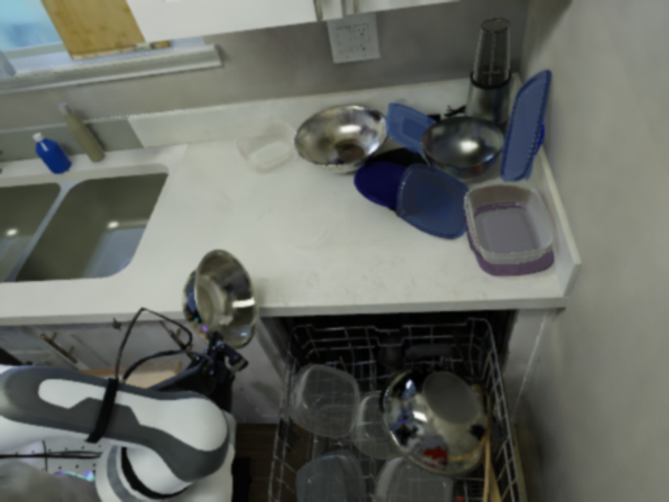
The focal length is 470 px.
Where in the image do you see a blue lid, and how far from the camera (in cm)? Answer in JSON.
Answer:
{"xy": [434, 216], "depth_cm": 107.8}

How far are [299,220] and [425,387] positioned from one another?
0.51 meters

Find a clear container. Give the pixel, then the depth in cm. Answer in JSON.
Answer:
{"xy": [315, 409], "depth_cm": 110.2}

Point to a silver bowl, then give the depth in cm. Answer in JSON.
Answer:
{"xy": [224, 296], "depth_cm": 101.4}

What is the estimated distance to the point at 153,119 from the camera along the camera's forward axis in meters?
1.45

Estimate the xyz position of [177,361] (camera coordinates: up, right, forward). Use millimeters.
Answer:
(-273, -390, 1168)

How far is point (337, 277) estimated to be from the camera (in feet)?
3.51

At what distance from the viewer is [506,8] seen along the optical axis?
3.772 ft

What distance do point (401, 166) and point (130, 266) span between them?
0.74 meters

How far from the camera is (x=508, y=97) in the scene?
1188 millimetres

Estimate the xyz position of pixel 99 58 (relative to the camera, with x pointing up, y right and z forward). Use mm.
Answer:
(542, -660, 1328)

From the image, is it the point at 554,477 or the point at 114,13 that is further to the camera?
the point at 114,13

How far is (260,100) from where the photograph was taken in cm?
139.3

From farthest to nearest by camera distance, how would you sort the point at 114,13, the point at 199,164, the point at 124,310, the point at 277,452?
the point at 277,452 → the point at 199,164 → the point at 114,13 → the point at 124,310

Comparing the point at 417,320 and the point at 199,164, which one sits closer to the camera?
the point at 199,164

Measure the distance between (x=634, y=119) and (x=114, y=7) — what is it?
123.5 centimetres

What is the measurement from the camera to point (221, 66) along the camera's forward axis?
131.6 cm

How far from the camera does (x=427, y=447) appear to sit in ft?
3.40

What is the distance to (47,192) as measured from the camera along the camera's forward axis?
5.264 ft

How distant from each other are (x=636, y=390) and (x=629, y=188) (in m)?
0.28
